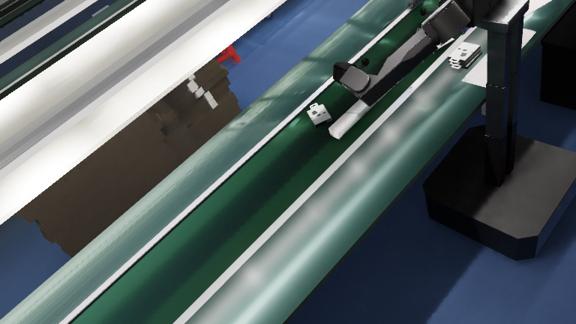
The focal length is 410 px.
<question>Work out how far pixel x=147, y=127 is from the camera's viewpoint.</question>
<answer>2.86m</answer>
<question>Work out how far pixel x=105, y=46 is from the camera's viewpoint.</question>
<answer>1.44m</answer>
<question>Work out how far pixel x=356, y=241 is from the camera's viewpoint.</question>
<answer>1.61m</answer>
